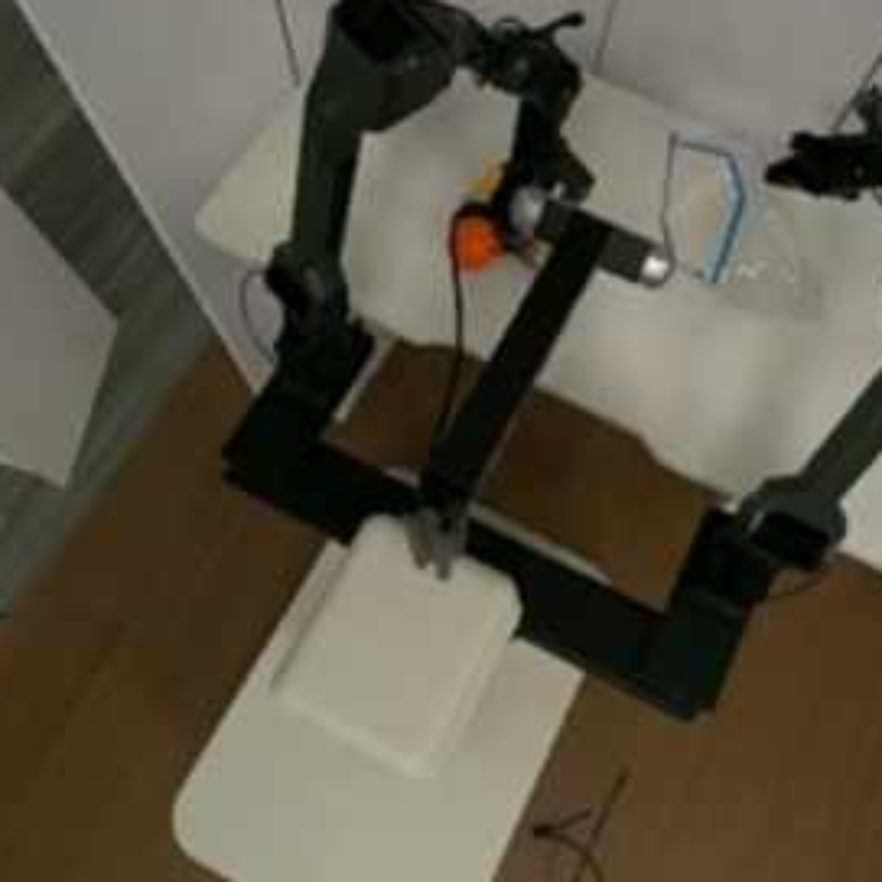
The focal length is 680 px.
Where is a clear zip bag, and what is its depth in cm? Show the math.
Position in the image: (763, 245)
Edges: (702, 137), (761, 321)
Size in pixels = √((761 − 702)² + (321 − 137)²) = 193 px
True size ≈ 27.6 cm
Distance = focal length × true size / size in pixels = 680 × 27.6 / 193 = 97.2 cm
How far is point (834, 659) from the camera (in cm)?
164.2
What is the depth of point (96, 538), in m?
1.633
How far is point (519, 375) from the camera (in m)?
0.408
